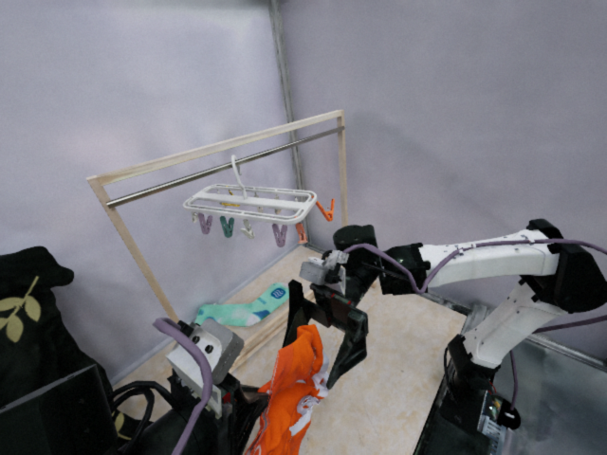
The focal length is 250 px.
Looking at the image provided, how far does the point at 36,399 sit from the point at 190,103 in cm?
74.6

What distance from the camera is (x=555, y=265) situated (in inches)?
14.48

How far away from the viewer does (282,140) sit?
3.311ft

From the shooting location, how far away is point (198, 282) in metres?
0.89

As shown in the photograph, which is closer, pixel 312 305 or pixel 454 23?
pixel 312 305

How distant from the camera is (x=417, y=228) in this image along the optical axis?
2.823 ft

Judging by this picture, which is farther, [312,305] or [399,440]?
[399,440]

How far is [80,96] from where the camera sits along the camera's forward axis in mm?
548

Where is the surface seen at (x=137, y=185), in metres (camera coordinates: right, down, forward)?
(-0.446, -0.114, 0.674)

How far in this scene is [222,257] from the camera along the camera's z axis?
941 millimetres

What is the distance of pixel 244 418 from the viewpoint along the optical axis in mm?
283

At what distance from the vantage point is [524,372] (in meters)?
0.67

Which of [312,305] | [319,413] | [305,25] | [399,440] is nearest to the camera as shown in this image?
[312,305]

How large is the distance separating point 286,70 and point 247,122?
0.24m

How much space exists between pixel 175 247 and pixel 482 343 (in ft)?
2.74

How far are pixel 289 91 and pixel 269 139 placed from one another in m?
0.19

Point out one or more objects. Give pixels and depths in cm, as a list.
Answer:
- wooden drying rack stand [95, 182]: 38.5 cm
- green sock [242, 316]: 87.9 cm
- orange underwear [281, 421]: 37.3 cm
- white hanger [256, 202]: 56.1 cm

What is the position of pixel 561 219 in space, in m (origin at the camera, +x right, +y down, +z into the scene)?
(0.618, -0.019, 0.597)
